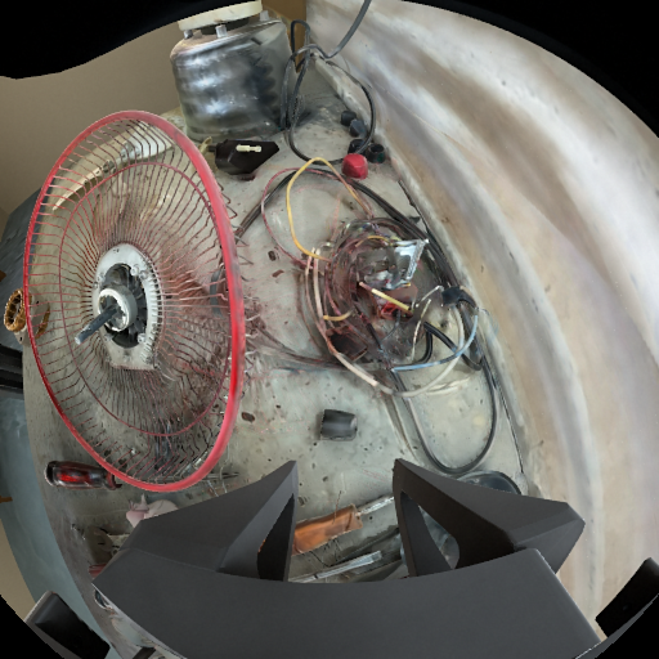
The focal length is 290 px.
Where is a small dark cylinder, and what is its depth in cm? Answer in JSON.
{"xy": [334, 424], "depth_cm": 20.1}
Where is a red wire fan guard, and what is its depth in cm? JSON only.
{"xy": [135, 336], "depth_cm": 20.7}
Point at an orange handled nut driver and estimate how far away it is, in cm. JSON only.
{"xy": [345, 523], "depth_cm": 18.4}
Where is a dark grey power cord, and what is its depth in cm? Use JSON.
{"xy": [308, 53], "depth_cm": 22.9}
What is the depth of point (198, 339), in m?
0.239
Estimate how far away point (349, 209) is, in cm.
27.5
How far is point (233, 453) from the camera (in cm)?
21.3
